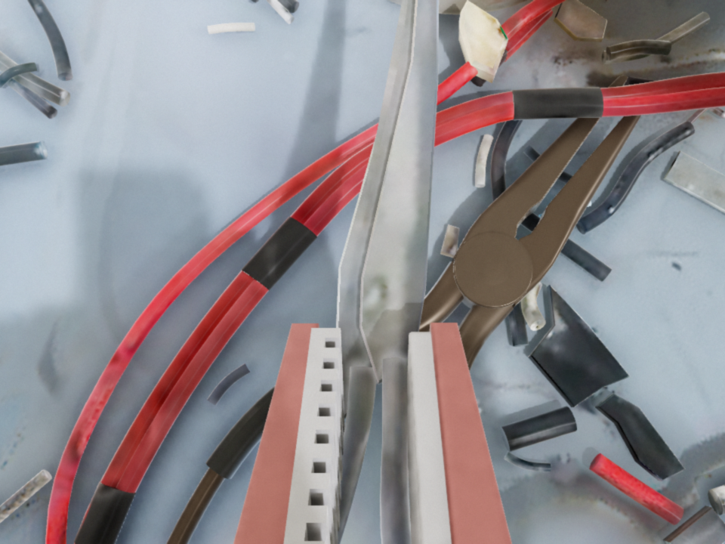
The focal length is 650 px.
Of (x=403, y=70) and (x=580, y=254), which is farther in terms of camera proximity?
(x=580, y=254)

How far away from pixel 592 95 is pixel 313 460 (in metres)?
0.114

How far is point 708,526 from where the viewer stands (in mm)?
140

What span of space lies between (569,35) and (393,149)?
0.092m

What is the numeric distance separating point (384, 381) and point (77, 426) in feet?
0.286

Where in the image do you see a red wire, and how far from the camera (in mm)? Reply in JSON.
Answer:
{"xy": [133, 335], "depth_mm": 153}

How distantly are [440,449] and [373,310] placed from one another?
0.032 metres

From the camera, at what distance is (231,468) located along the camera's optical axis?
0.143 meters

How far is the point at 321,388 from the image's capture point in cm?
8.3

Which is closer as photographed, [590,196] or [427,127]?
[427,127]

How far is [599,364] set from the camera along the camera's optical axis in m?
0.149

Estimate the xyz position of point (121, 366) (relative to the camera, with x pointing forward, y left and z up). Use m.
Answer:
(0.152, 0.056, -0.022)

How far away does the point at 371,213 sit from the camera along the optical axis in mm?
108

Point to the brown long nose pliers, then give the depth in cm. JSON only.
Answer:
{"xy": [485, 257], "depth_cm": 14.7}

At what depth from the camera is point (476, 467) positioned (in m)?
0.071

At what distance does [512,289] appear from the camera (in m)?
0.145

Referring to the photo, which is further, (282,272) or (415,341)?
(282,272)

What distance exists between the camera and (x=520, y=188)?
0.495ft

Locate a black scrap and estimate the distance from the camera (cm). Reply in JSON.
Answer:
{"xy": [569, 347], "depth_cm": 15.0}

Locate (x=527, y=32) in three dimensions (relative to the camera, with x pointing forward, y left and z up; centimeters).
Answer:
(16.9, -4.3, 6.2)
